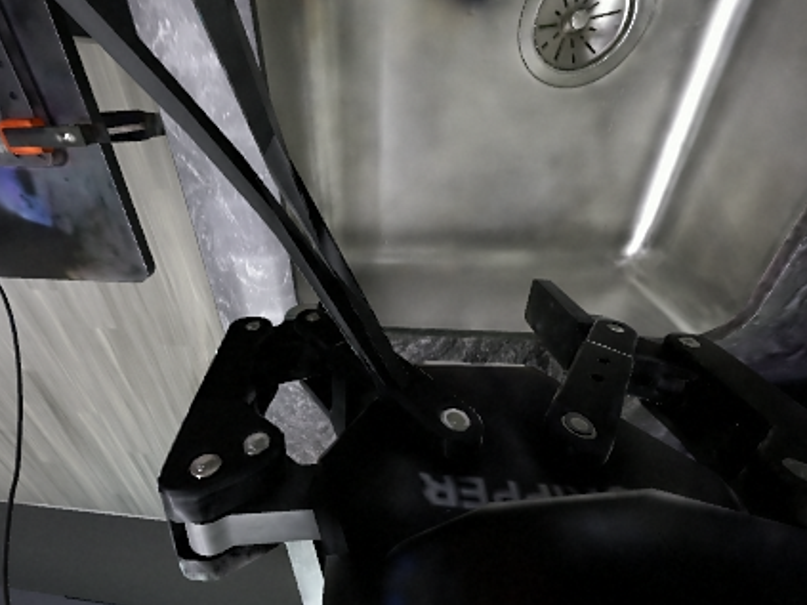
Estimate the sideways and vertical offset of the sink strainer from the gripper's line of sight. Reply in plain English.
Translate 16.3cm right and 16.9cm up.
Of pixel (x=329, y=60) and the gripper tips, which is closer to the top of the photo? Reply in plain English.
Pixel (x=329, y=60) is closer to the top edge than the gripper tips.
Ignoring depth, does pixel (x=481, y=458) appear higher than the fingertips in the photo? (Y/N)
N.
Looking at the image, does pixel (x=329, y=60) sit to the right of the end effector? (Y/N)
N
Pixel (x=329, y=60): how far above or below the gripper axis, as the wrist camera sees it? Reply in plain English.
13.3cm up.
